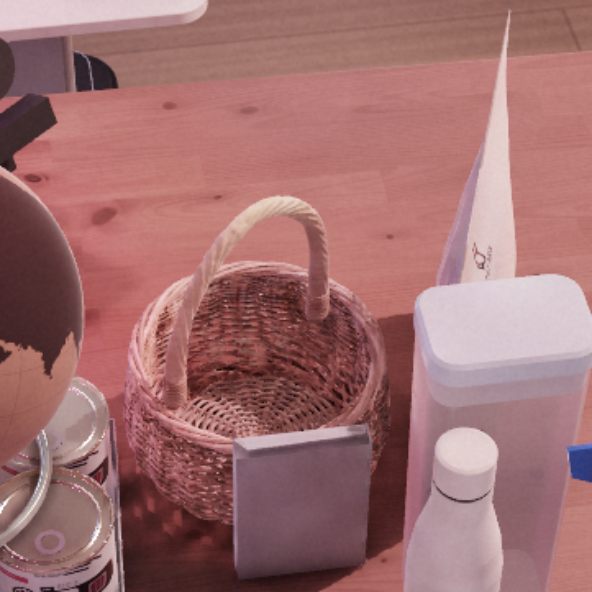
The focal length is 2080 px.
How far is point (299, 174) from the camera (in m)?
1.959
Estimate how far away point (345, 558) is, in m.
1.628
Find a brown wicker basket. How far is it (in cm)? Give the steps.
Position in the image: (317, 299)
Opposite edges: (126, 432), (368, 310)
Size in the image = √((368 − 126)² + (432 − 310)²) = 271 px
Actual size ≈ 21.6 cm
Depth = focal length × actual size ÷ size in the image = 2080 × 21.6 ÷ 271 = 165.8 cm
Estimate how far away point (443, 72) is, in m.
2.060
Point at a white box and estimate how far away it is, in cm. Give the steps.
Position in the image: (279, 512)
Opposite edges: (232, 509), (368, 494)
Size in the image = √((368 − 232)² + (509 − 494)²) = 137 px
Actual size ≈ 10.4 cm
Depth = focal length × actual size ÷ size in the image = 2080 × 10.4 ÷ 137 = 157.9 cm
